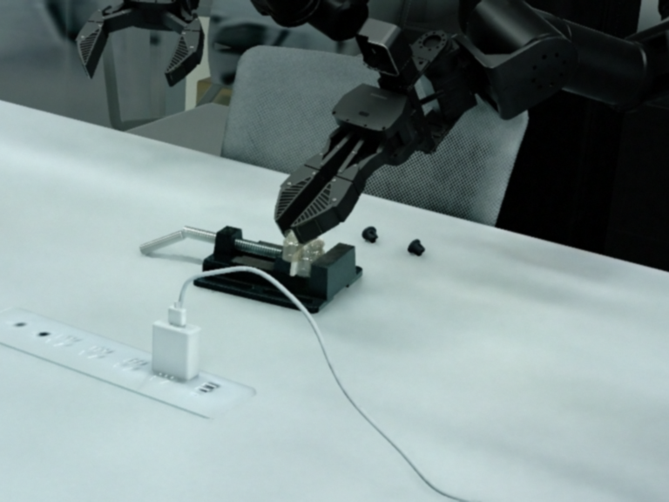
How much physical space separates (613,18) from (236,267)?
1.010 metres

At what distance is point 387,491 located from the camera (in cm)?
120.1

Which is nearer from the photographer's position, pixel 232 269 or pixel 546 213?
pixel 232 269

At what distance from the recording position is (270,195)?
1876mm

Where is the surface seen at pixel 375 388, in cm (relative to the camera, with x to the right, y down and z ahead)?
(3.9, 13.1, 137.7)

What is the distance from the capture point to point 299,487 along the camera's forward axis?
1196 millimetres

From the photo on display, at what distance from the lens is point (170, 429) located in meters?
1.275

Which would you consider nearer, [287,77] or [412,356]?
[412,356]

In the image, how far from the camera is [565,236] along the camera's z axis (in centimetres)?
228.1

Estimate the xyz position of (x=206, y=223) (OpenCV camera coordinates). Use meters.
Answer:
(-0.156, -0.033, 1.763)

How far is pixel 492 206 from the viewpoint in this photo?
1831 mm

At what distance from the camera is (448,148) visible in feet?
6.203

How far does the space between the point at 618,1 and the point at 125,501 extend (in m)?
1.267

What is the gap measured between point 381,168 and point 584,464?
0.750 meters

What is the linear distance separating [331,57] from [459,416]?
798 mm

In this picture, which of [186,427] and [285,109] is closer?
[186,427]

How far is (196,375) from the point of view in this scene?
1365mm
